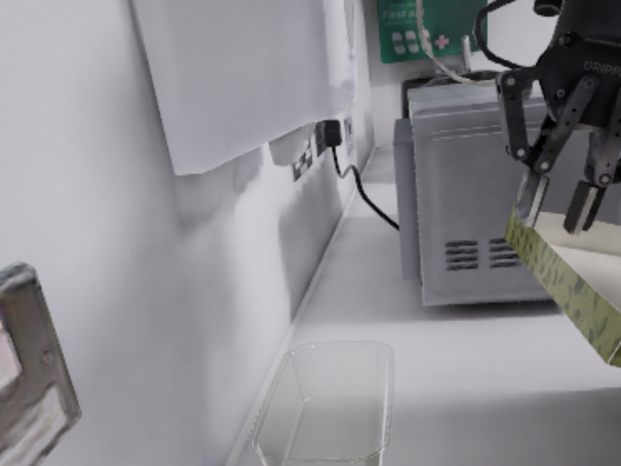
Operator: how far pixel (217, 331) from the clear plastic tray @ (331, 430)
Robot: approx 5.5 inches
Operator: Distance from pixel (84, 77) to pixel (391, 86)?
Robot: That's roughly 73.8 inches.
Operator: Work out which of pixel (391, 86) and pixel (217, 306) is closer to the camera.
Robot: The nearer one is pixel (217, 306).
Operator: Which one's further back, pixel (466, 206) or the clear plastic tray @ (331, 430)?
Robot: It's pixel (466, 206).
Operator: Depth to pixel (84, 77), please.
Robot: The depth is 12.8 inches.
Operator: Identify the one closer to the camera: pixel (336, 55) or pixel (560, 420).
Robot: The closer one is pixel (336, 55).
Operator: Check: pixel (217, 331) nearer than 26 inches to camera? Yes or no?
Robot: Yes.
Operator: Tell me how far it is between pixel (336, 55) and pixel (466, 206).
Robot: Close to 12.0 inches.
